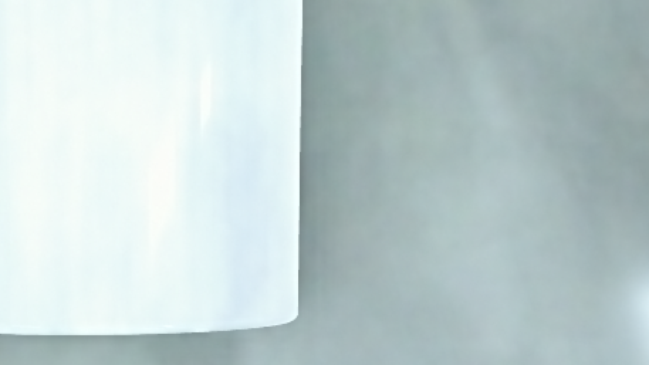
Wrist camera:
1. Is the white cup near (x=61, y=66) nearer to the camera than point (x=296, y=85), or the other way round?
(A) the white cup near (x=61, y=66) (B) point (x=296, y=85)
A
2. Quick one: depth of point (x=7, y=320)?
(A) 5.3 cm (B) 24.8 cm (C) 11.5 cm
C
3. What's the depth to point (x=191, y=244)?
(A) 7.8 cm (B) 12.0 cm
B
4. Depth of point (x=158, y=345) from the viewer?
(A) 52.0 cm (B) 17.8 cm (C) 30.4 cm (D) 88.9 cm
B
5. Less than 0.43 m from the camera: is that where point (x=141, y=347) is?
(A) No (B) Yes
B
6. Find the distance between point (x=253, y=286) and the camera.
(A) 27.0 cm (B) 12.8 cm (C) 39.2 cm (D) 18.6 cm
B
